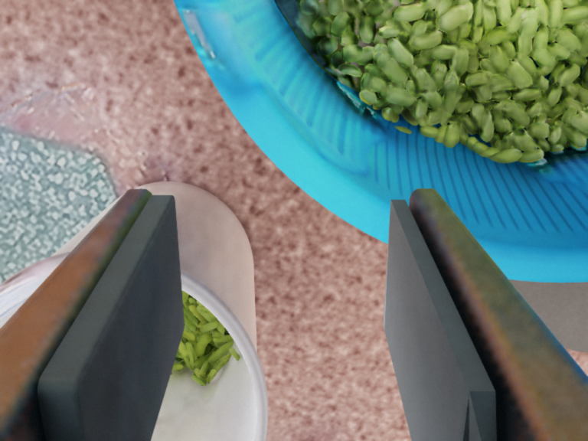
range to the surface at (8, 389): 5 cm
the surface at (432, 4) camera distance: 38 cm
depth to the surface at (144, 184): 90 cm
camera proximity the surface at (277, 81) vs the surface at (128, 285): The surface at (128, 285)
lens-to-surface at (233, 14) distance: 31 cm
measured depth of the surface at (537, 263): 33 cm
